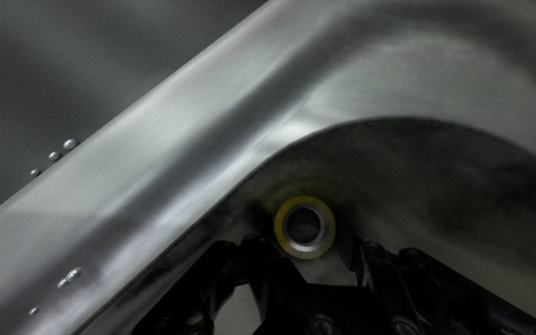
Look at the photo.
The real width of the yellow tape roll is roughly 4.5 cm.
